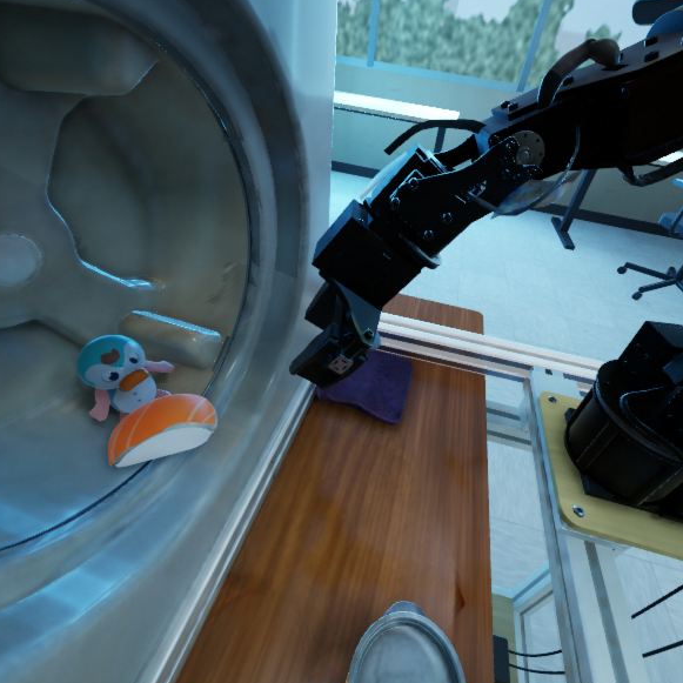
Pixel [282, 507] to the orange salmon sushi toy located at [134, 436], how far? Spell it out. one hundred fifty-one millimetres
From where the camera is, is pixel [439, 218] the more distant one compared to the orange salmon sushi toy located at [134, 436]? no
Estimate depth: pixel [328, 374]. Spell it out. two hundred twenty-two millimetres
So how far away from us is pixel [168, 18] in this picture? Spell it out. one hundred forty-five millimetres
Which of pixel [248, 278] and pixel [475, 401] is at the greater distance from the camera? pixel [475, 401]
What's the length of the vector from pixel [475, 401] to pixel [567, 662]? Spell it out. two hundred thirty-one millimetres
